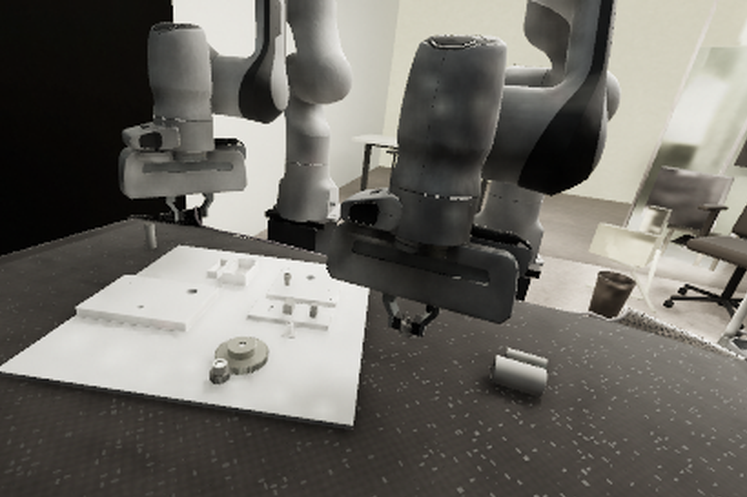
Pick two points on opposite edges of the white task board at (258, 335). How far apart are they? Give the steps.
Actual size ≈ 38.0 cm
Endpoints: (76, 307), (362, 351)
Size in pixels = sqrt((362 - 76)^2 + (351 - 307)^2) = 289 px
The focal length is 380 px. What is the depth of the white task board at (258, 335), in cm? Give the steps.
Distance = focal length * actual size / size in pixels = 380 * 38.0 / 289 = 50.0 cm
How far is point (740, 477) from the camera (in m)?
0.379
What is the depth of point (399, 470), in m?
0.350
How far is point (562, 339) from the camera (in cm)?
58.4
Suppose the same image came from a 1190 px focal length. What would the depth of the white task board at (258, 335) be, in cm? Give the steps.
Distance = focal length * actual size / size in pixels = 1190 * 38.0 / 289 = 156.5 cm
